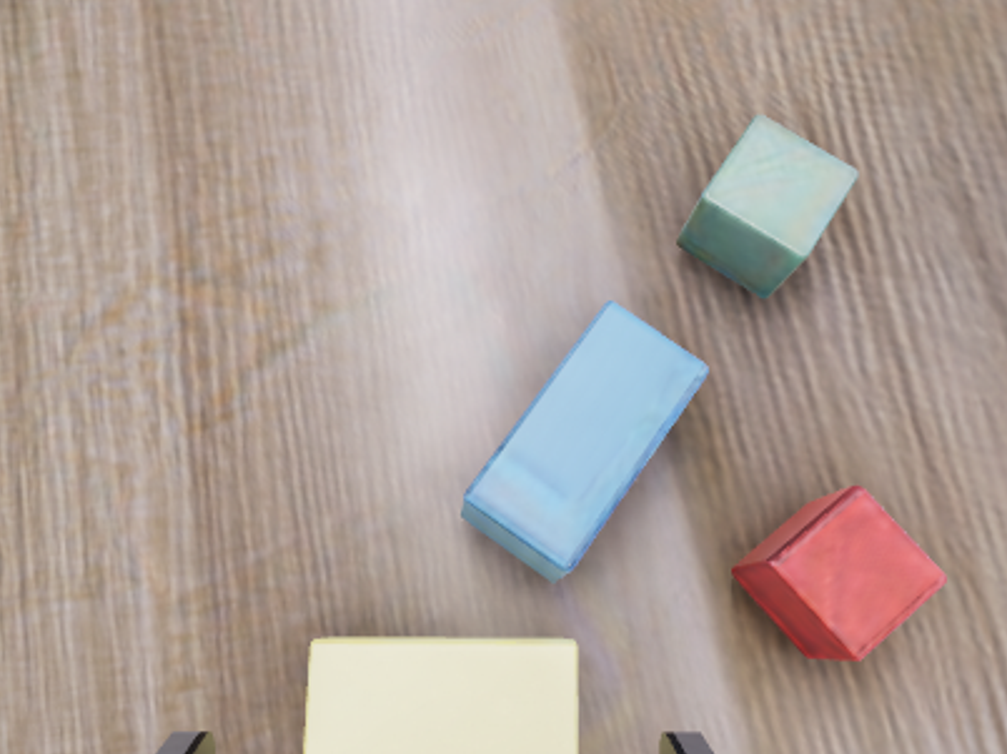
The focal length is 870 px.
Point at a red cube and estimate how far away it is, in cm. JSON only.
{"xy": [860, 592], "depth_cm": 19.6}
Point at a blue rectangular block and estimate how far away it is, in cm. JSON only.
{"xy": [564, 504], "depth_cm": 20.0}
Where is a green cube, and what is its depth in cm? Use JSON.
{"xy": [760, 221], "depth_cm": 21.7}
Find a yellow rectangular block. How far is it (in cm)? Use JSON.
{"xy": [399, 692], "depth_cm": 19.2}
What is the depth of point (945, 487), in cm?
23.2
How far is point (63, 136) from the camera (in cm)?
25.5
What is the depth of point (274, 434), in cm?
23.5
